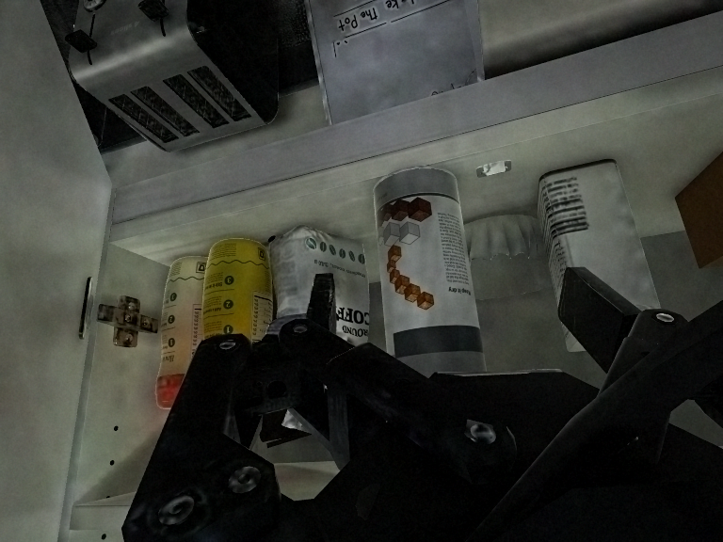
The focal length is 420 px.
**Question:** How do the surface at (608, 253) and the surface at (405, 537) compare, which is closer to the camera?
**Answer:** surface at (405, 537)

**Question:** How do the surface at (488, 3) and the surface at (139, 19) compare, which is closer to the camera?
**Answer:** surface at (488, 3)

**Question:** How do the surface at (681, 467) and the surface at (51, 169) compare, which is closer to the camera?
**Answer:** surface at (681, 467)

**Question:** Tell me how far into the scene the surface at (389, 540) sits, measured from the camera. (in inches) Just the number.
**Answer:** 2.6

